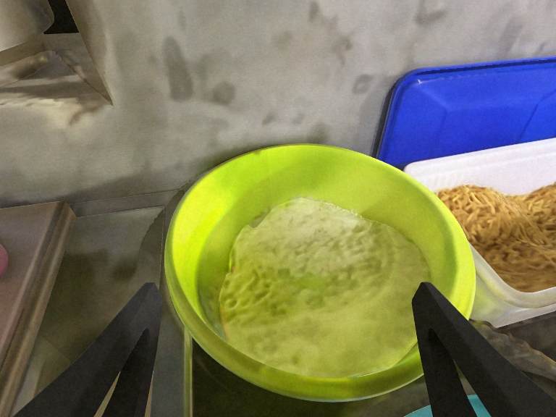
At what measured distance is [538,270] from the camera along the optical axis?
32.5 centimetres

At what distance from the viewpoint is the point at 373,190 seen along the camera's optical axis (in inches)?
14.13

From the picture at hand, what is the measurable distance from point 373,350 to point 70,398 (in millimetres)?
238

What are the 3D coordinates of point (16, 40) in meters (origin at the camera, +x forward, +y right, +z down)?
(0.295, -0.231, -0.149)

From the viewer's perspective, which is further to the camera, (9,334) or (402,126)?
(402,126)

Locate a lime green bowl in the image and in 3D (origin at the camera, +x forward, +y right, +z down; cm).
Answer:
(410,208), at (33.0, 13.1, 0.0)

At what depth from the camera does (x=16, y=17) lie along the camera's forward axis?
0.291 metres

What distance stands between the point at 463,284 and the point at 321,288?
0.439 ft

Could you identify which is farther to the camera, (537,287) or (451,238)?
(537,287)

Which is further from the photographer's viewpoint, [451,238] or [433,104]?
[433,104]

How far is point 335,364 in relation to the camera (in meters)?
0.264

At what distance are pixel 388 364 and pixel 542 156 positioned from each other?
32.1 cm

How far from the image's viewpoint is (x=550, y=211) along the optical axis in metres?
0.414

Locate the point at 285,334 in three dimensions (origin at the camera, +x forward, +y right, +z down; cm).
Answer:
(30.1, 0.7, 11.4)

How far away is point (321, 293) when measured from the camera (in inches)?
13.23

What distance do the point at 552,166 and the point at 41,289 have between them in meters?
0.551

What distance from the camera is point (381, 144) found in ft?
1.234

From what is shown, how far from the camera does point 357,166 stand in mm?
355
